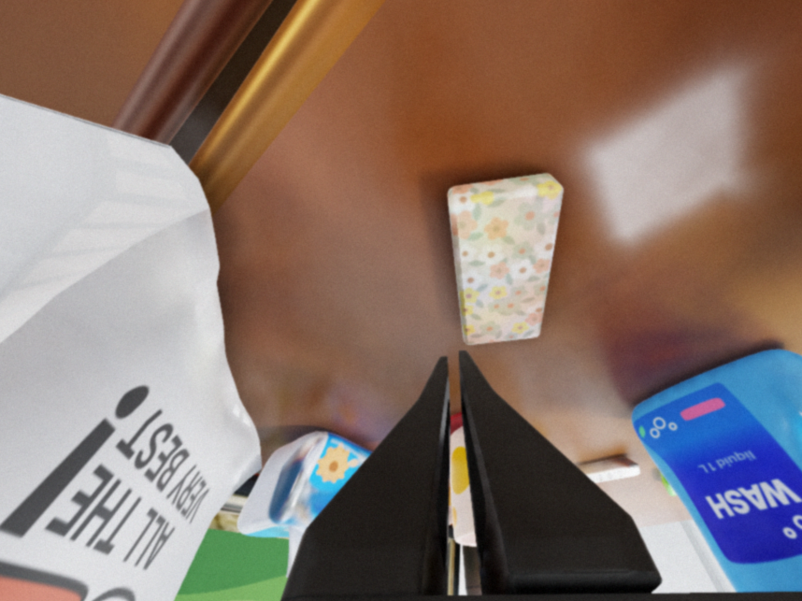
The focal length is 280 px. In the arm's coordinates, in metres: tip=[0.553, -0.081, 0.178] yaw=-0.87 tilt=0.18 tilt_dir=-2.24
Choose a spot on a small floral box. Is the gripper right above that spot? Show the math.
Small floral box: at (486, 249)
Going straight down, the gripper lands at: (444, 258)
Gap right in the image ≈ 0.023 m
Gap up in the image ≈ 0.018 m
Image right, in the arm's axes = (cos(yaw), sin(yaw)) = (cos(-0.87), sin(-0.87)) = (0.645, -0.764)
Image up, in the arm's axes = (-sin(yaw), cos(yaw)) = (0.764, 0.645)
Move = gap right × image right + gap up × image up = 0.023 × (0.645, -0.764) + 0.018 × (0.764, 0.645) = (0.029, -0.006) m
Goal = tip + move = (0.553, -0.081) + (0.029, -0.006) = (0.582, -0.087) m
Distance to move = √(0.029² + (-0.006)²) = 0.030 m
Lined up (within 0.02 m)? 0.030 ≥ 0.02, so no
